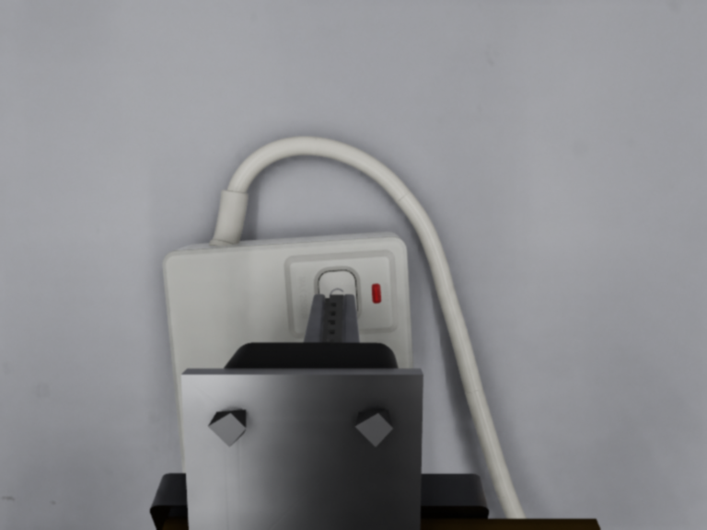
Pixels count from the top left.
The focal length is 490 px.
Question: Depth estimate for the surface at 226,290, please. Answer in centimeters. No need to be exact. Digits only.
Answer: 17

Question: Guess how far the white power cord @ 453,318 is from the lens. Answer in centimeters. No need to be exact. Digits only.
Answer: 19

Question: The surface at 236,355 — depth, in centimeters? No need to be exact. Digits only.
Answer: 7

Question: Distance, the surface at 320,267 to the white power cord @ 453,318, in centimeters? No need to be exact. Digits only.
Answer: 6

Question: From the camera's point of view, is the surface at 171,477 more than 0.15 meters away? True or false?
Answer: False

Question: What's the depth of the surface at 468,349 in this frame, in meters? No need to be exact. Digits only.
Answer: 0.19

